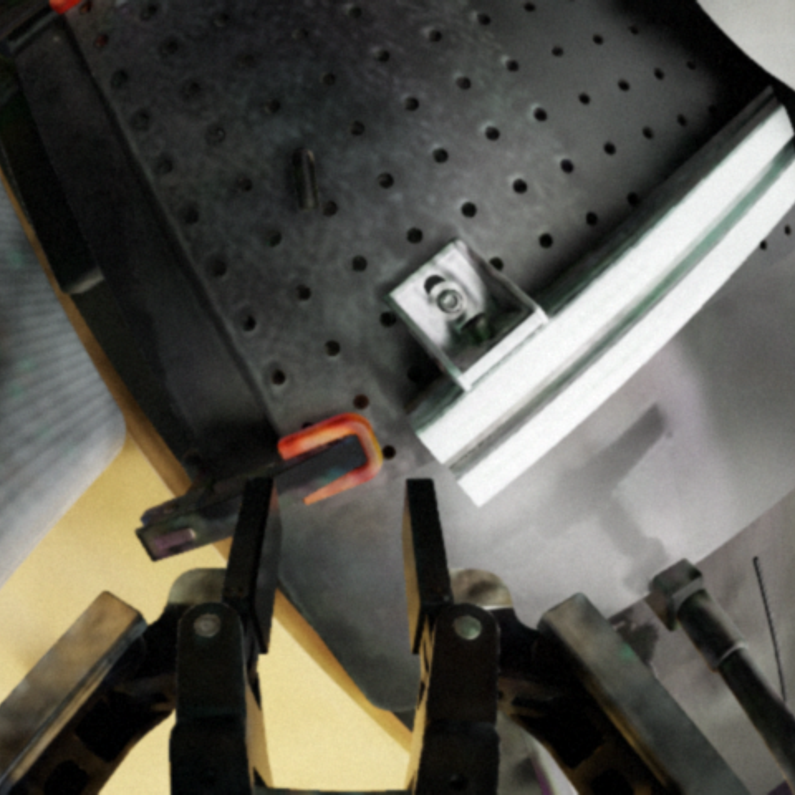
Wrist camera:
- Along the approach axis only, how far from the fingertips to the small dark cylinder at pixel (305,181), in cm?
= 10.4
- Along the approach axis only, how far from the fingertips to the spot at pixel (158,166), in cm?
= 11.6
- Along the approach axis only, how far from the fingertips to the spot at pixel (290,721), in cm?
= 3.2
